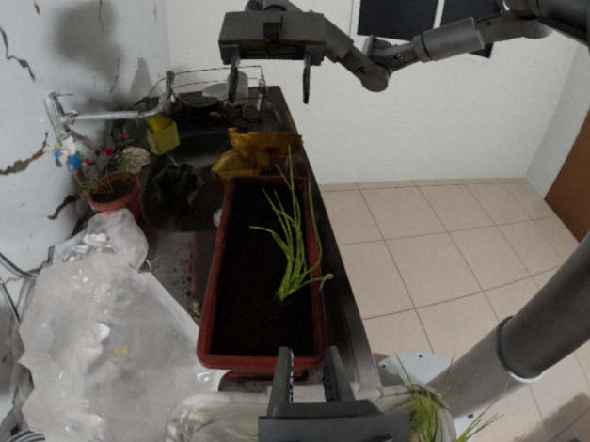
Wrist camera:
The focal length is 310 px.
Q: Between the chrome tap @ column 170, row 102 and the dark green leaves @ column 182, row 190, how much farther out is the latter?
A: Approx. 18.2 centimetres.
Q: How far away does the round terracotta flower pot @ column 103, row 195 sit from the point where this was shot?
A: Approx. 53.7 centimetres.
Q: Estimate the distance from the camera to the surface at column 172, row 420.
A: Approx. 22.1 centimetres.
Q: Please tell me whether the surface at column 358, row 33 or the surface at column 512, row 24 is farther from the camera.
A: The surface at column 358, row 33.
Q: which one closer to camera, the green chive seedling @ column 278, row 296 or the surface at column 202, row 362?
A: The surface at column 202, row 362.
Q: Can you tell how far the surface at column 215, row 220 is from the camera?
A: Approx. 79.4 centimetres.
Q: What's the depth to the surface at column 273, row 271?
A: Approx. 40.1 centimetres.
